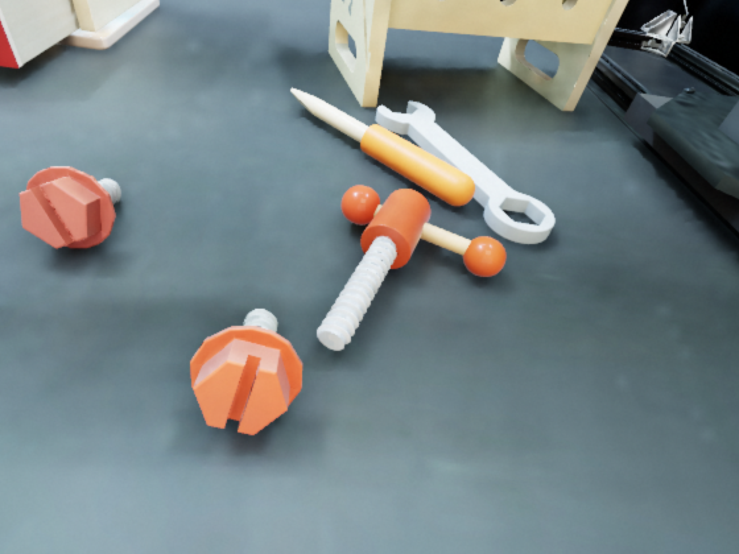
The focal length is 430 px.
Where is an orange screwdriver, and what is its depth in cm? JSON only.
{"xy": [400, 156], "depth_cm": 25.5}
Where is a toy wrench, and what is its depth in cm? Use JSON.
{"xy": [533, 209], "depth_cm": 24.7}
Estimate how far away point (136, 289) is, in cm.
17.4
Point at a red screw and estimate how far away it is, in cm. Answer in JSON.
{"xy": [226, 371], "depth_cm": 11.9}
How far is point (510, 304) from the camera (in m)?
0.198
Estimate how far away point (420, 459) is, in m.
0.139
